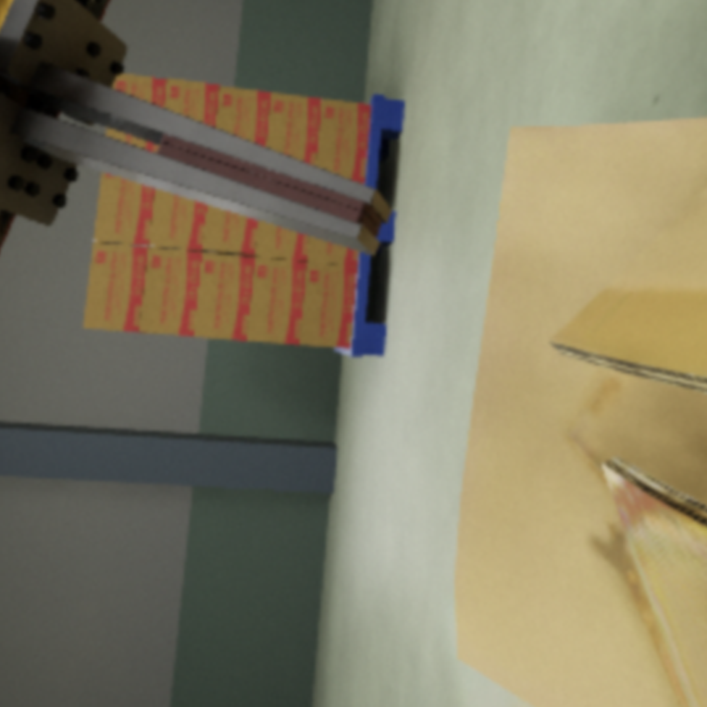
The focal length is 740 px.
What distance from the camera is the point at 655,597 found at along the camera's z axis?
29.1cm

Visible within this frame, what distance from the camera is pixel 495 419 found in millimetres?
384

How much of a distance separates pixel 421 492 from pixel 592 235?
1.76 meters

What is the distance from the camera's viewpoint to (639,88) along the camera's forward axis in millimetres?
877

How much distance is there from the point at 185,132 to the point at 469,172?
1.67 metres

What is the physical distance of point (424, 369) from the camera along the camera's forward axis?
2149mm

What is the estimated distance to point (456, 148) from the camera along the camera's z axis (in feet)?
6.32

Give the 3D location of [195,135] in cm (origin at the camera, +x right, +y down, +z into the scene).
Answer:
(-3.7, -5.2, 17.3)

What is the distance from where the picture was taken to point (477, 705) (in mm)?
1424

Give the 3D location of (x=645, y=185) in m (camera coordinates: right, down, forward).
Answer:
(0.137, -0.079, 0.334)

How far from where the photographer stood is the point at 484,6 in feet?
5.60

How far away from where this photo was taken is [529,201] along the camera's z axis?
0.38 meters

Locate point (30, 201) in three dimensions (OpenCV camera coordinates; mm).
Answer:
(-86, -42, 202)

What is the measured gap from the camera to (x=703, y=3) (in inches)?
29.06
